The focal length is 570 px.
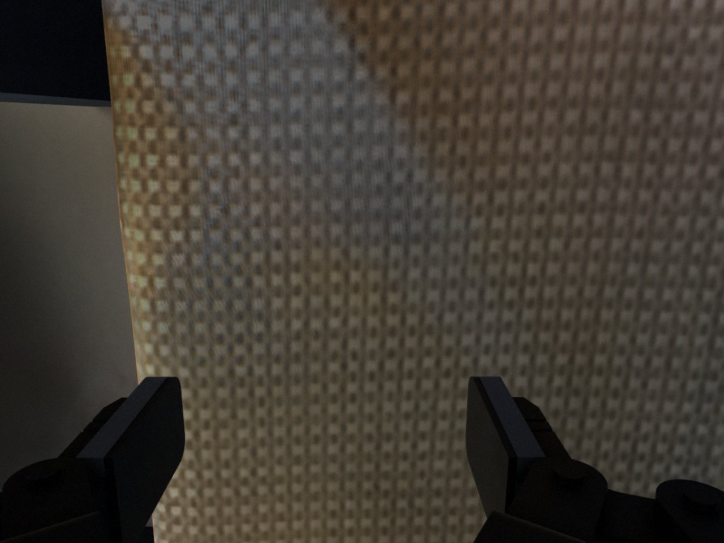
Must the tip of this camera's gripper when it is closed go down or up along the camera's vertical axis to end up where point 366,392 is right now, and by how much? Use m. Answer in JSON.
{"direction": "down", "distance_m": 0.060}

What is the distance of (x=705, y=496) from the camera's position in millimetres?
87

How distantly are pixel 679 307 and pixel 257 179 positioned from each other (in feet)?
1.06

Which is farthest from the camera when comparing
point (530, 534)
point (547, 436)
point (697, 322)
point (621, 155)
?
point (697, 322)

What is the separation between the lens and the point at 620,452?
45.4 centimetres

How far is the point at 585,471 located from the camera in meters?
0.10

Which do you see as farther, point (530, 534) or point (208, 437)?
point (208, 437)

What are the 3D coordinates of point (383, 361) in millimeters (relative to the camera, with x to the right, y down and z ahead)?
(17, 69, 440)

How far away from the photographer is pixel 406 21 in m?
0.38

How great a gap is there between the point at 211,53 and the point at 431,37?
14.8cm

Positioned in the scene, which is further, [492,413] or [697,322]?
[697,322]

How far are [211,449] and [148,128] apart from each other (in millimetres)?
252

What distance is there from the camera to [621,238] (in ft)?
1.35

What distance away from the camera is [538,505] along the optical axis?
0.09 meters

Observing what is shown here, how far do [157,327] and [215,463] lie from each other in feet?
0.40

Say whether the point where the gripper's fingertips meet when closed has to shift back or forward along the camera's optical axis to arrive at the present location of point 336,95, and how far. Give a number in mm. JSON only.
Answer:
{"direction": "forward", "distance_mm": 250}

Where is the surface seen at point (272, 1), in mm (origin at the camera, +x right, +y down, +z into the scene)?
(-58, -177, 375)

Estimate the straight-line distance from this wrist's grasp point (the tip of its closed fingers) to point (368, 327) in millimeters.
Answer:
293

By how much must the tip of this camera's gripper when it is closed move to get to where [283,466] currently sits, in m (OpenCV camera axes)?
(-0.055, 0.125, 0.326)

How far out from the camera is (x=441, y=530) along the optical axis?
0.48 metres

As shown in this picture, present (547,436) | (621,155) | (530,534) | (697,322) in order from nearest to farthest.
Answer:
1. (530,534)
2. (547,436)
3. (621,155)
4. (697,322)

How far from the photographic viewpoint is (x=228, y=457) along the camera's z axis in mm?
462

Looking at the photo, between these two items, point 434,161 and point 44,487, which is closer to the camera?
point 44,487

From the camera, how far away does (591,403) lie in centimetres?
44.5

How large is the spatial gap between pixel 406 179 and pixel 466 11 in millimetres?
115

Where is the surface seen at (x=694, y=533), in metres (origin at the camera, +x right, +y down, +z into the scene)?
(0.047, 0.037, 0.081)

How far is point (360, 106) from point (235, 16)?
100 millimetres
